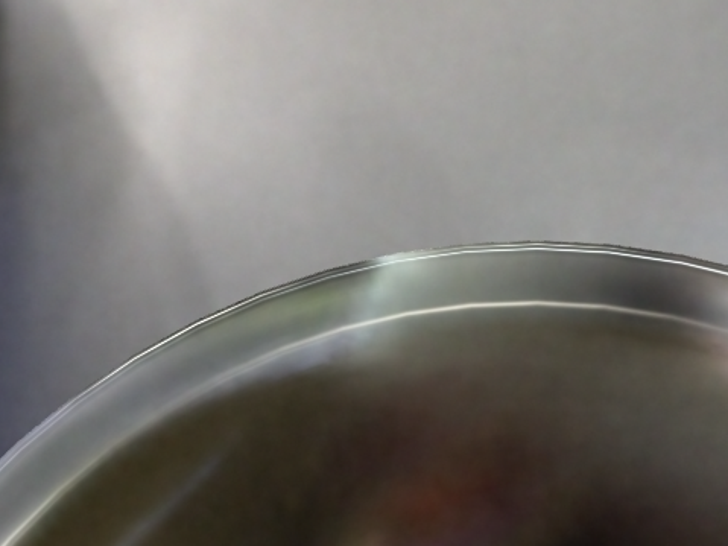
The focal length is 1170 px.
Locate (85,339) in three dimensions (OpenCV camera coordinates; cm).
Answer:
(-6.2, 1.5, 26.5)

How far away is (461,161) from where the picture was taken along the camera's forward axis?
0.259 meters

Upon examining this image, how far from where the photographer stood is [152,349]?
0.147m

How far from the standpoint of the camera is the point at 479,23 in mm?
268

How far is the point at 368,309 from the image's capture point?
0.474ft

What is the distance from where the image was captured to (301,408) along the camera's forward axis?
0.157m

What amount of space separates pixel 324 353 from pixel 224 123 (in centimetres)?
13.7

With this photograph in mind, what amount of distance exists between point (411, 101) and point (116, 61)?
0.073 meters

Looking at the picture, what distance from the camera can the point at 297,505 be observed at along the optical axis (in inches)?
7.19

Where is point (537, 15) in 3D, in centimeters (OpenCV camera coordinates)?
(4.0, -5.9, 26.5)

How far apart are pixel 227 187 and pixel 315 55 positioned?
0.037 meters

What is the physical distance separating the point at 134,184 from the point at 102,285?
2.4 cm

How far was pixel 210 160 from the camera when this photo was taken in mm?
271

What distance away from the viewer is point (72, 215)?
0.901 ft

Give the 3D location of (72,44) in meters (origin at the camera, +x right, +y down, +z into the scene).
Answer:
(-0.070, -0.055, 0.287)

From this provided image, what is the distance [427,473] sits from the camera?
0.620 feet
